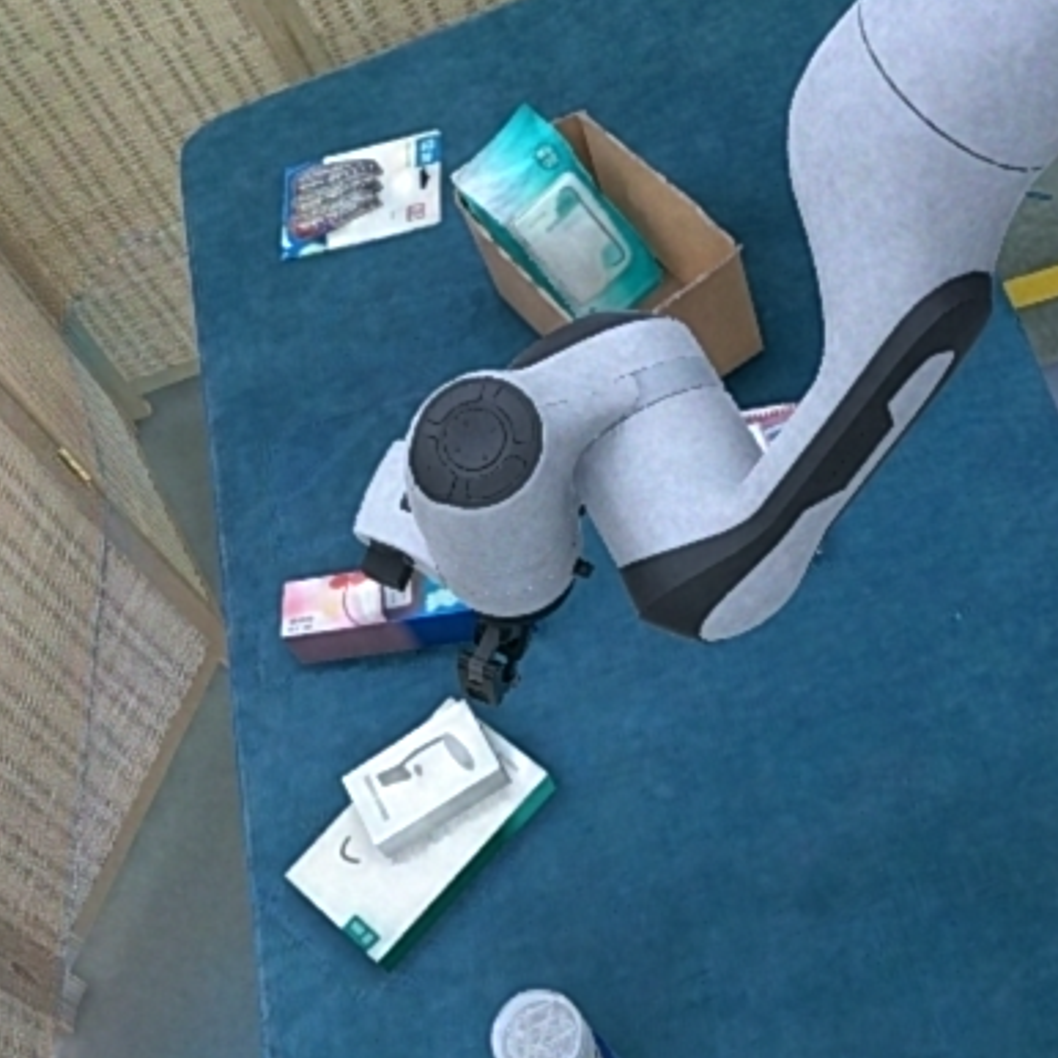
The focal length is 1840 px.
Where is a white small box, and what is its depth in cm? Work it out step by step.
Position in the image: (398, 788)
Edge pixels: (362, 819), (489, 740)
Size in pixels = sqrt((489 - 362)**2 + (819 - 740)**2) = 150 px
True size ~ 11.3 cm
Depth = focal length * true size / size in pixels = 1840 * 11.3 / 150 = 138.6 cm
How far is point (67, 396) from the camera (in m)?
2.34
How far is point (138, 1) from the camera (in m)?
2.20
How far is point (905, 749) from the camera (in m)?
1.32
